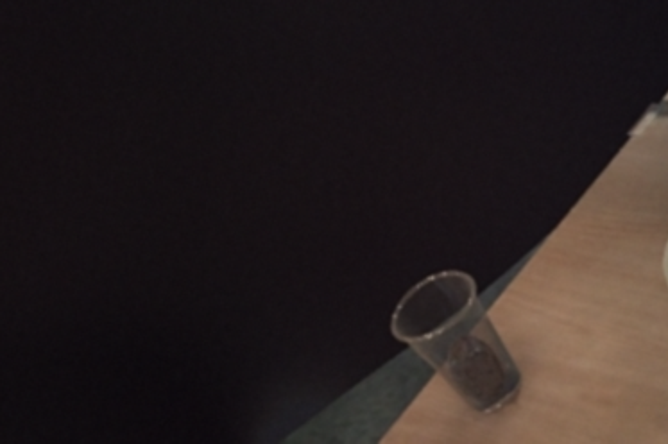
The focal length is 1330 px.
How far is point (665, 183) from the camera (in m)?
1.111
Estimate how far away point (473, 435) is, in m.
0.991
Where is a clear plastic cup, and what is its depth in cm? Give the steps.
Pixel: (445, 341)
Edge pixels: (413, 288), (518, 388)
Span in pixels = √((518 − 413)² + (388 − 288)²) = 145 px
Actual span ≈ 10.9 cm
Distance from the camera = focal length × actual span ÷ span in pixels = 1330 × 10.9 ÷ 145 = 100.0 cm
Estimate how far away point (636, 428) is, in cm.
90.9
